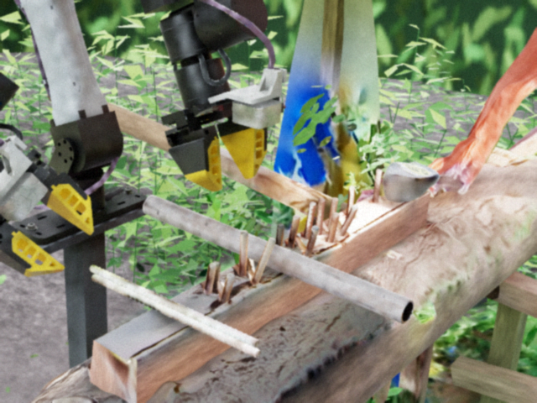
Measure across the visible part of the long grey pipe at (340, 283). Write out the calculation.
True size ≈ 2.6 cm
Endpoints: (336, 295), (345, 272)
Size in the image = sqrt((345 - 336)^2 + (295 - 272)^2) = 25 px
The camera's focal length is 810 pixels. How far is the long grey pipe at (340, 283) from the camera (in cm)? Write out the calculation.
Distance from the camera = focal length * true size / size in the image = 810 * 2.6 / 25 = 84.2 cm
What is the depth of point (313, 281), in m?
0.90
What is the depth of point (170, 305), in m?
0.83
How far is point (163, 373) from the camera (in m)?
0.80
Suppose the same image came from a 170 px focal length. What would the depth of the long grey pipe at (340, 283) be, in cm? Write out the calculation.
Distance from the camera = focal length * true size / size in the image = 170 * 2.6 / 25 = 17.7 cm
